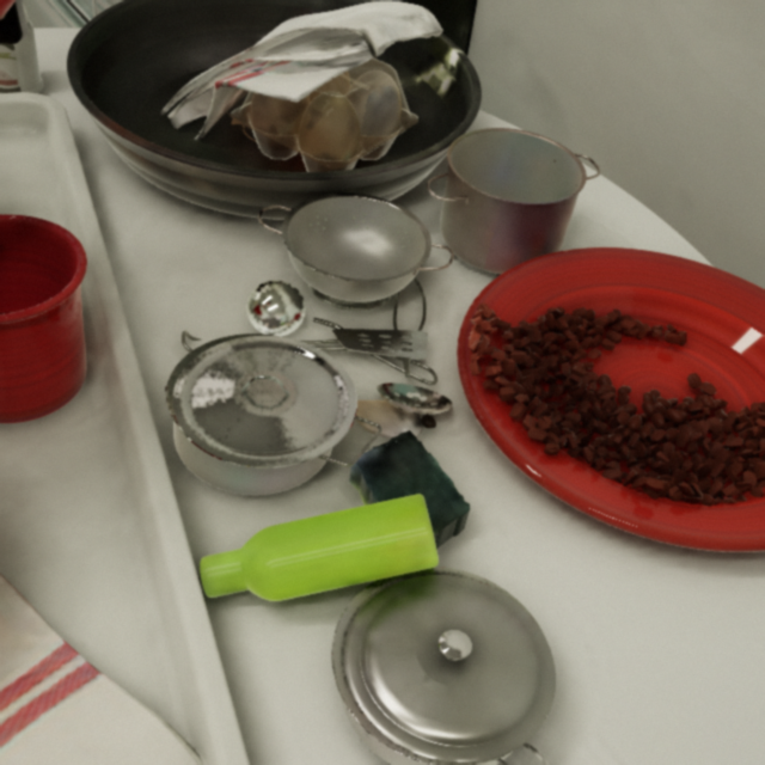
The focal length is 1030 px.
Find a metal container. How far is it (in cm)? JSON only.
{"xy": [494, 190], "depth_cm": 76.8}
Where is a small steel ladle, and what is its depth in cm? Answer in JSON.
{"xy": [274, 314], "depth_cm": 64.0}
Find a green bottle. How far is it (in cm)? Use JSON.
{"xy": [369, 538], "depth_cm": 47.9}
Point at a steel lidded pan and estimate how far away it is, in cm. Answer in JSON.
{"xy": [393, 757], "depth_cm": 44.0}
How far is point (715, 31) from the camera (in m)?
0.831
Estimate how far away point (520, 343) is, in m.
0.627
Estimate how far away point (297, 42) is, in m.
0.787
